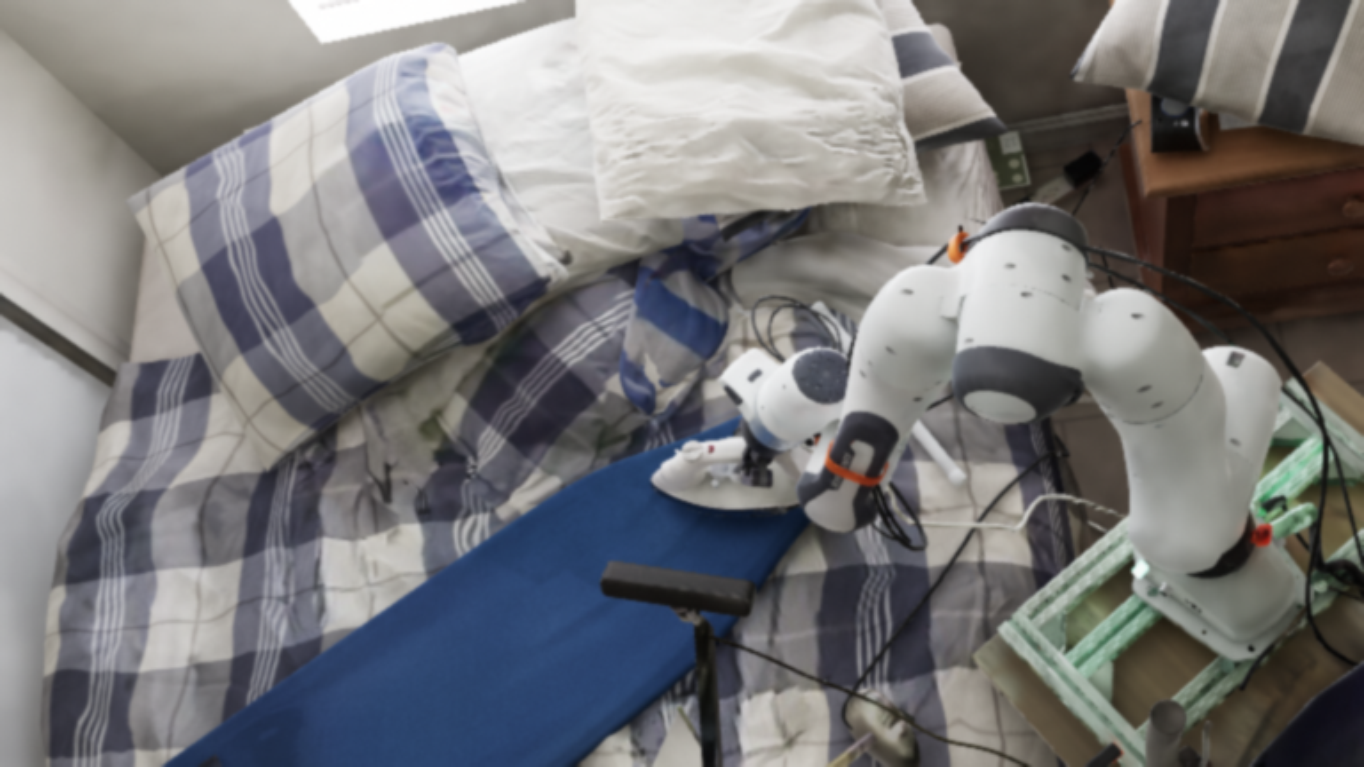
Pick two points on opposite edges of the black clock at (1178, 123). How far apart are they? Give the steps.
Real size ≈ 8.7 cm
Edge pixels: (1150, 123), (1207, 123)
Size in the image = 1207 - 1150 = 57 px
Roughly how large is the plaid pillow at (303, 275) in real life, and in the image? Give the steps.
Real size ≈ 54.2 cm
Edge pixels: (193, 336), (495, 170)
Size in the image = √((495 - 193)² + (336 - 170)²) = 345 px
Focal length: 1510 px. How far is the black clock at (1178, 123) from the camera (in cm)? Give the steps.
Distance = focal length × real size / size in the image = 1510 × 8.7 / 57 = 230.5 cm
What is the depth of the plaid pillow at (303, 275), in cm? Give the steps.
Distance = focal length × real size / size in the image = 1510 × 54.2 / 345 = 237.2 cm
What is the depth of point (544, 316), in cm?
227.5
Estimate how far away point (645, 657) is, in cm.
213.1
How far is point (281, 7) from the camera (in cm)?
258.3
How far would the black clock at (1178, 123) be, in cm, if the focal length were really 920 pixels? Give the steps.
Distance = focal length × real size / size in the image = 920 × 8.7 / 57 = 140.4 cm
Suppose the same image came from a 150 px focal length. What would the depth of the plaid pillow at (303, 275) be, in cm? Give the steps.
Distance = focal length × real size / size in the image = 150 × 54.2 / 345 = 23.6 cm
